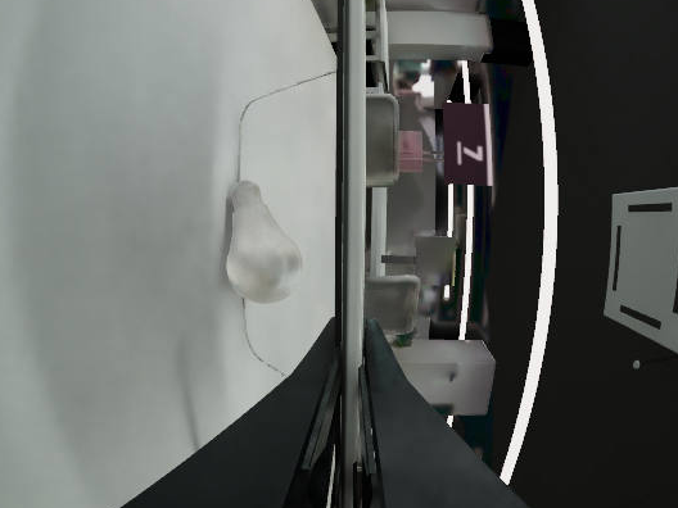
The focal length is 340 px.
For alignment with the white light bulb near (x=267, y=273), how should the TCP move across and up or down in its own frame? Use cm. 6.6 left, 7.4 down
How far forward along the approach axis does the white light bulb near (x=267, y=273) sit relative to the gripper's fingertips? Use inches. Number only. 5.1
